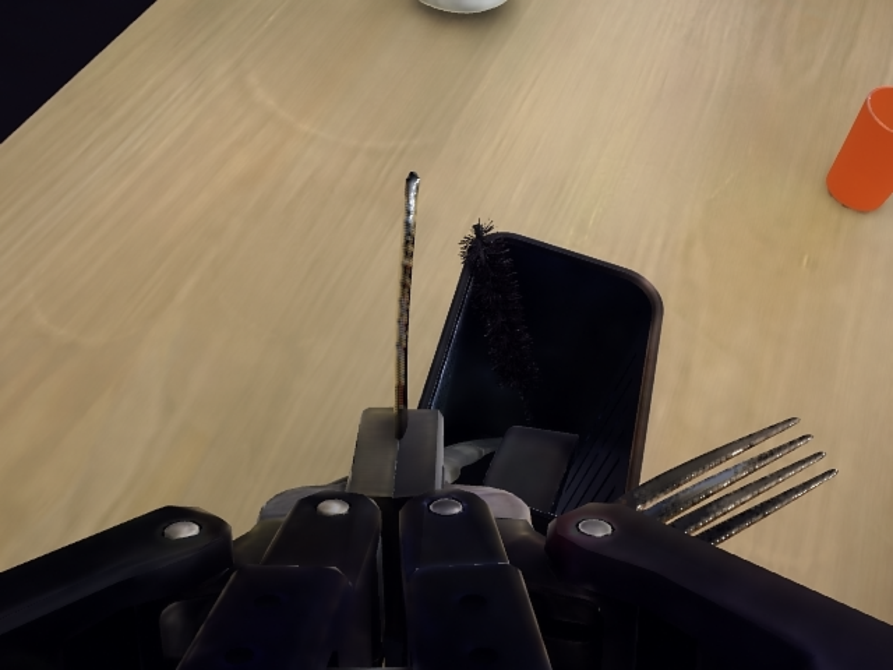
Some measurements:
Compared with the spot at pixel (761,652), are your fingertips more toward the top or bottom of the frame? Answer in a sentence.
The fingertips are nearer the top of the frame than the spot at pixel (761,652).

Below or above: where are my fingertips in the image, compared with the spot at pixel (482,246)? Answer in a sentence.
In the image, the fingertips are below the spot at pixel (482,246).

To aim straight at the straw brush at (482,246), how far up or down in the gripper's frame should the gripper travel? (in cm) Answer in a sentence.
Aligning the fingers with the straw brush, as seen in the wrist camera, takes a vertical move of 1.0 cm up.

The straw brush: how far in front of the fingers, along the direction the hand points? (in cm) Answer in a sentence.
Along where the gripper points, the separation between its tips and the straw brush is 13.6 cm.

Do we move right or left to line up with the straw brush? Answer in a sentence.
Aligning the TCP with the straw brush requires a shift to the right.

